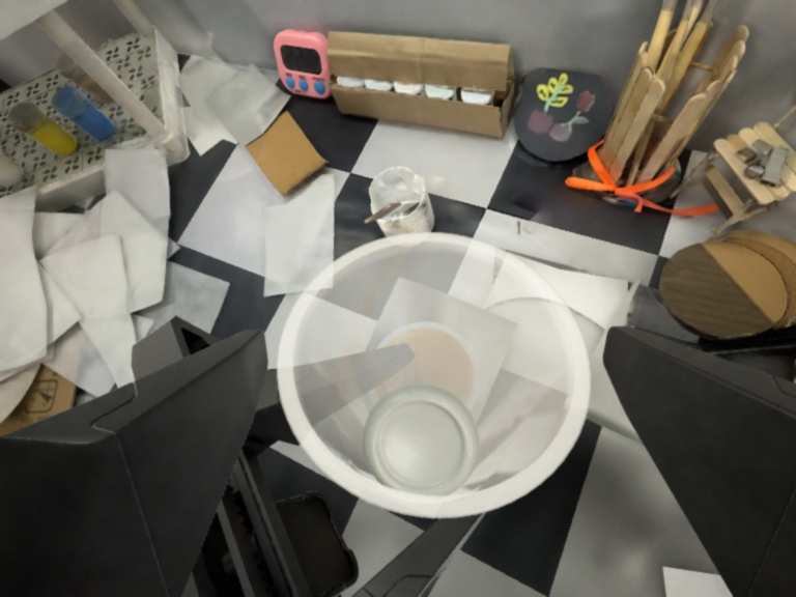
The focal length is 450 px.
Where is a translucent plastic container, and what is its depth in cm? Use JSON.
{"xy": [445, 366], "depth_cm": 17.4}
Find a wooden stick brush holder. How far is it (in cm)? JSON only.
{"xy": [627, 118], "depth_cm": 31.3}
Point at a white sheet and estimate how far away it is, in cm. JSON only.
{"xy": [18, 390], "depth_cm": 41.3}
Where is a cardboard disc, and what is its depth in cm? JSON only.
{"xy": [745, 292], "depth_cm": 30.9}
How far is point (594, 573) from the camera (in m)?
0.287
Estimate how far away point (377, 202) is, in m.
0.385
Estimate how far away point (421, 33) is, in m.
0.400
